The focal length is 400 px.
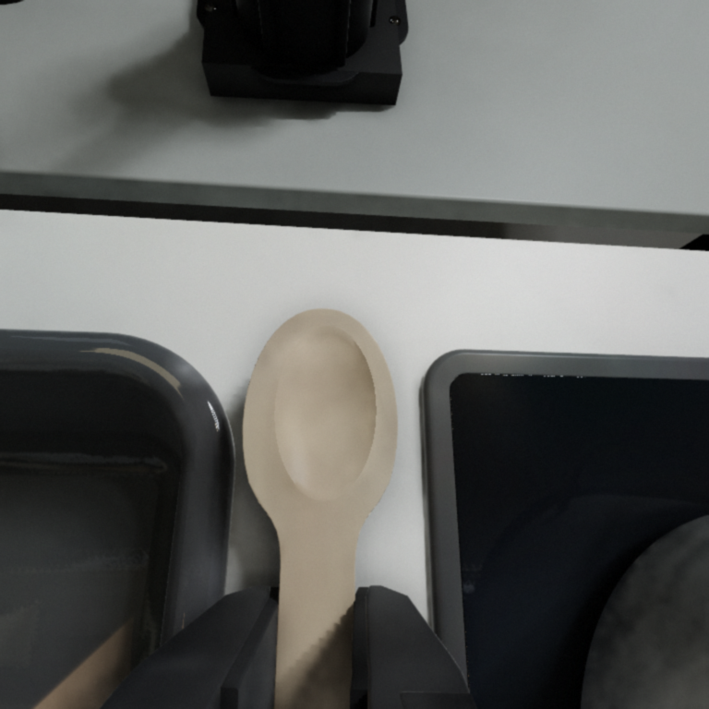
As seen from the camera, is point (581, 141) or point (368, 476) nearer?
point (368, 476)

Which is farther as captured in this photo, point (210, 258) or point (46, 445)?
point (46, 445)

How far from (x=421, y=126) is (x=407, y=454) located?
0.895ft

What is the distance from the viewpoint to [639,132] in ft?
1.044

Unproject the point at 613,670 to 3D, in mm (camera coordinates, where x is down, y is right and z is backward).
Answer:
(66, 54, -84)

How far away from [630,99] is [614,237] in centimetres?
58.9

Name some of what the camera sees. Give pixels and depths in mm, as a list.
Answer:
- wooden spoon (323,437): 94 mm

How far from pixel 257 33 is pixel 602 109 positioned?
0.269m

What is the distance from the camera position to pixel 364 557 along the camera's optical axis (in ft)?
0.345

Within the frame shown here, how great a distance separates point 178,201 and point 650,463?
0.995ft

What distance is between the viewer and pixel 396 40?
0.942 feet

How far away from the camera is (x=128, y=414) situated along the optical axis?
0.136 metres

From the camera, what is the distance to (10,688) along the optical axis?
5.42 inches

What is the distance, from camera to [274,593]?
8.6 centimetres

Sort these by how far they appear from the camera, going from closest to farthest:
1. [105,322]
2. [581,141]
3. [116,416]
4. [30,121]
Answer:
[105,322] → [116,416] → [30,121] → [581,141]

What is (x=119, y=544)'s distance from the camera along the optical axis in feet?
0.503

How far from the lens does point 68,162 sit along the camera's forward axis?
10.29 inches

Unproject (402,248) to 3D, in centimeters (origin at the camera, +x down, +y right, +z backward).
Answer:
(-3.5, 1.6, -13.3)
